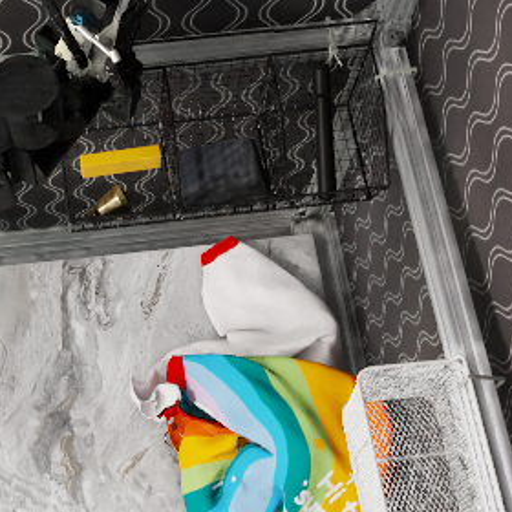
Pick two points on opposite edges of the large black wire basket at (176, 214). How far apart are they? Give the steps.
True span ≈ 16.7 cm
Edge pixels: (163, 66), (180, 221)
Span in the image = sqrt((180 - 163)^2 + (221 - 66)^2) = 156 px
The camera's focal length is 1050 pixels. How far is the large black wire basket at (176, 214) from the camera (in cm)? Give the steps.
Distance = focal length * true span / span in the image = 1050 * 16.7 / 156 = 112.4 cm
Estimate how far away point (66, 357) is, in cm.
138.3
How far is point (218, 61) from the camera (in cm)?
109.9
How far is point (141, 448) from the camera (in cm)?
134.2
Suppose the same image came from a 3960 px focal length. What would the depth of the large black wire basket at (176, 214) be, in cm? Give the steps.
Distance = focal length * true span / span in the image = 3960 * 16.7 / 156 = 423.9 cm
